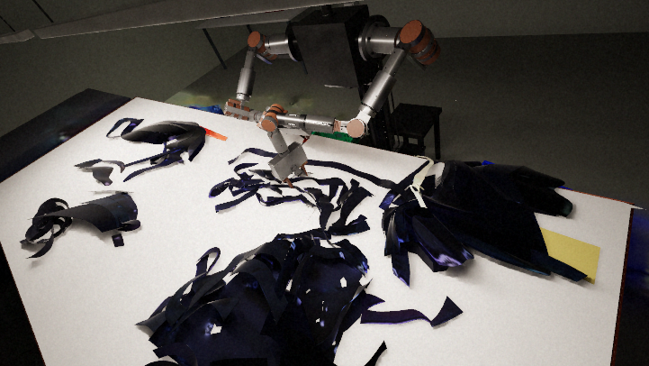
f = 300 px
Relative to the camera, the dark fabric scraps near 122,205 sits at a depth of 1.69 m.
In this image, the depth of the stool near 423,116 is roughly 1.98 m.
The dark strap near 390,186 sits 1.22 m from the camera.
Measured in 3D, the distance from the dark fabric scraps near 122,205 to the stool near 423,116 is 1.91 m.
